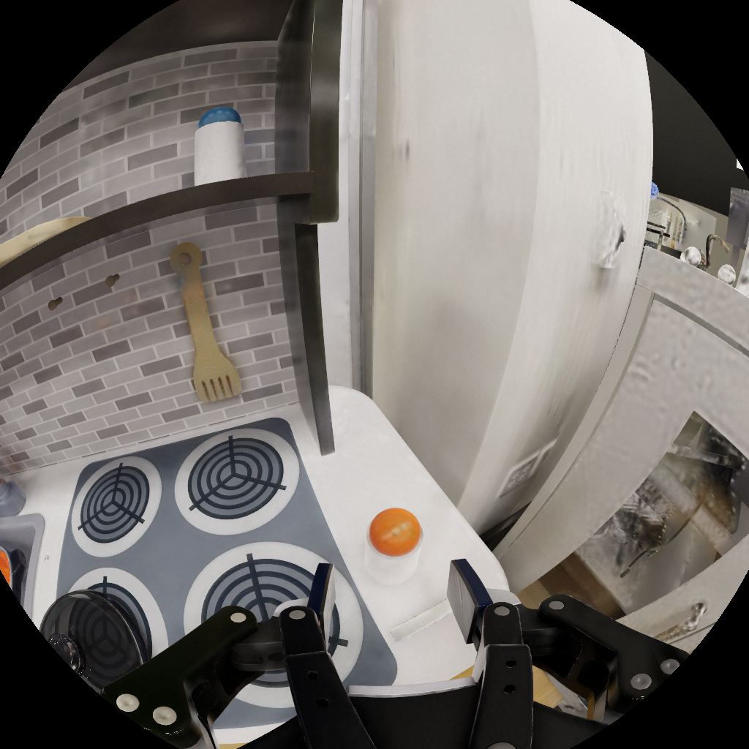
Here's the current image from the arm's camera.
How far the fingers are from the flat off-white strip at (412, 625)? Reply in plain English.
About 5.4 cm from the flat off-white strip at (412, 625).
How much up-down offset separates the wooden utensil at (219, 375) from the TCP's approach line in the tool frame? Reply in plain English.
Jog 10.8 cm up.
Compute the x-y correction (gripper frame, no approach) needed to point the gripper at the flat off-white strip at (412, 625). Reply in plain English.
In the tool frame, pointing the fingers straight at the flat off-white strip at (412, 625) calls for a shift of 1.3 cm right and 4.9 cm down.
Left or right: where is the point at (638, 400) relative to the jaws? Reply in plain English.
Right.
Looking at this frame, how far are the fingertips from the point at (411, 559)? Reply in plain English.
Distance is 2.3 cm.
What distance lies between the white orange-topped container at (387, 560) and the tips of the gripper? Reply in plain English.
Distance is 1.6 cm.
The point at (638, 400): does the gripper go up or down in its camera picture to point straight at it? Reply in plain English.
Up, in its own frame.
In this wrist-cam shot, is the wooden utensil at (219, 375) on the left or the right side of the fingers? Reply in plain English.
It's left for the wooden utensil at (219, 375).
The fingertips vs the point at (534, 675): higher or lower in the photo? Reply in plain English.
In the photo, the fingertips appear higher than the point at (534, 675).
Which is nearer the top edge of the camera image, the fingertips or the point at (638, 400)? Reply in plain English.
The point at (638, 400) is nearer the top of the camera image than the fingertips.
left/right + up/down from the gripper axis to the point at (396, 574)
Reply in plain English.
To line the gripper up with the point at (396, 574) in its own frame, it should move 0.4 cm right and 1.6 cm down.
